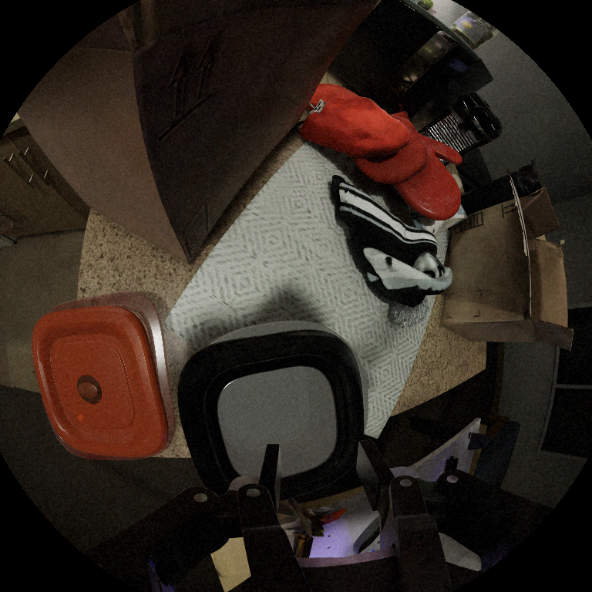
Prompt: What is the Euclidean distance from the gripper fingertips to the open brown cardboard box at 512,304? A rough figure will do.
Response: 38 centimetres

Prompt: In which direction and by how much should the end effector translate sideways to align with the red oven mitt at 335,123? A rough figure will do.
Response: Right 5 centimetres

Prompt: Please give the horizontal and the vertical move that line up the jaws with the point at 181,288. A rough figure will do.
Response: Left 14 centimetres, up 11 centimetres

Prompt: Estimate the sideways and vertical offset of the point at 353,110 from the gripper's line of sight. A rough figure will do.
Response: Right 8 centimetres, up 40 centimetres

